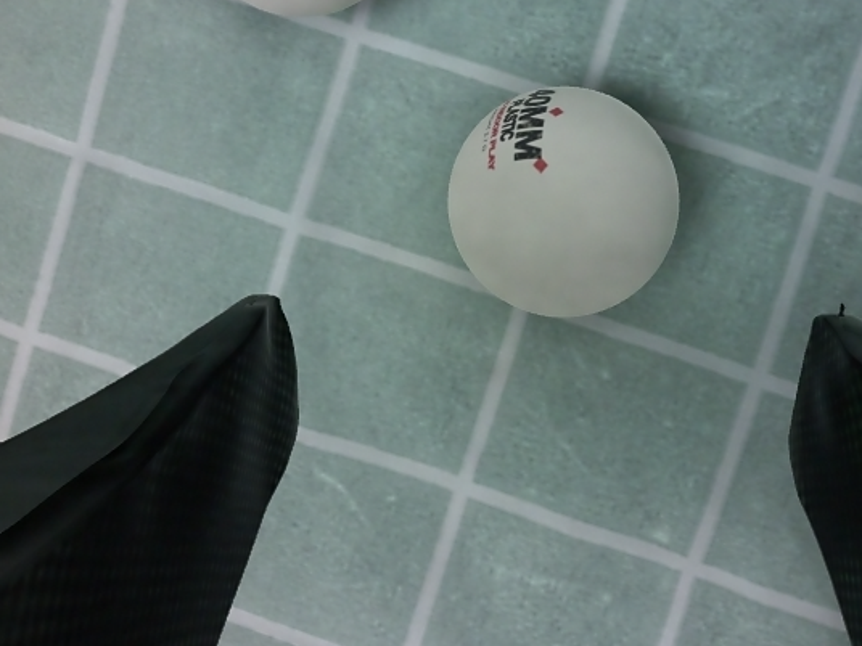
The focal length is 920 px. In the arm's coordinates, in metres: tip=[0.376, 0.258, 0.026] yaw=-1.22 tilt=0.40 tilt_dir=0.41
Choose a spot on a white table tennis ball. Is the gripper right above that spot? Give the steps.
White table tennis ball: at (549, 209)
Where the gripper would land: (560, 316)
Offset right in the picture ≈ -0.002 m
Offset up in the picture ≈ 0.018 m
Picture right, in the arm's axes = (cos(yaw), sin(yaw)) = (cos(-1.22), sin(-1.22)) = (0.344, -0.939)
Picture up, in the arm's axes = (-sin(yaw), cos(yaw)) = (0.939, 0.344)
Move = offset right * picture right + offset up * picture up = -0.002 * (0.344, -0.939) + 0.018 * (0.939, 0.344) = (0.016, 0.008) m
Target = tip + move = (0.376, 0.258) + (0.016, 0.008) = (0.392, 0.266) m
Distance to move = sqrt(0.016^2 + 0.008^2) = 0.018 m
Lined up (within 0.02 m)? 0.018 < 0.02, so yes
